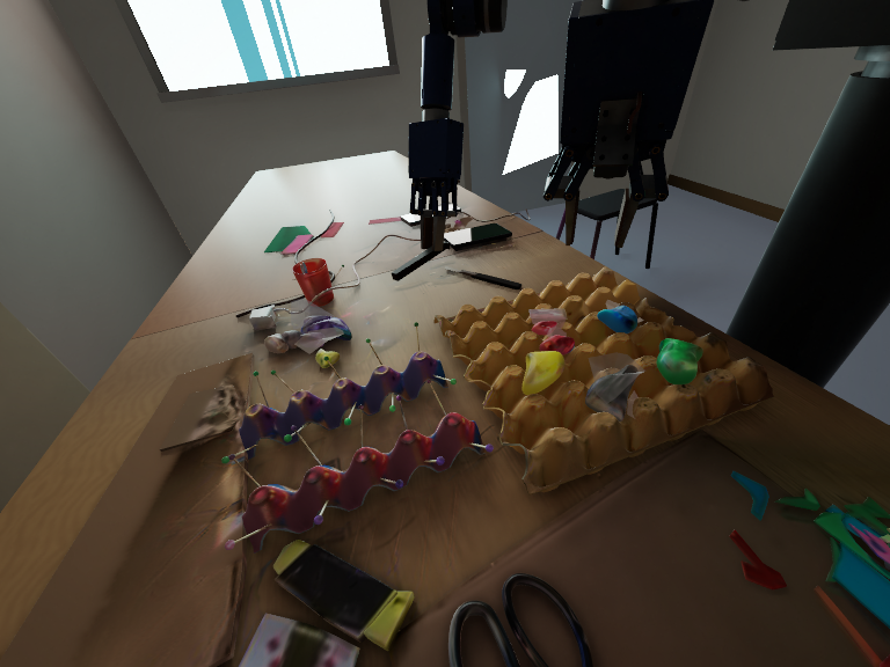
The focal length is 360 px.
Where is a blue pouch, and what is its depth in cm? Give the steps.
Location: (619, 320)
Opposite edges: (607, 308), (634, 329)
Apparent size = sqrt((634 - 607)^2 + (329 - 308)^2) = 34 px
Actual size ≈ 4.2 cm
Depth = focal length * actual size / apparent size = 360 * 4.2 / 34 = 44.5 cm
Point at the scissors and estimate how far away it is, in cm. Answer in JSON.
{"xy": [511, 618], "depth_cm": 25.9}
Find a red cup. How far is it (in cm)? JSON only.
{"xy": [316, 278], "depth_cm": 62.5}
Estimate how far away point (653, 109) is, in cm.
26.0
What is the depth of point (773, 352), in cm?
58.4
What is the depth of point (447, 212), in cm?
57.9
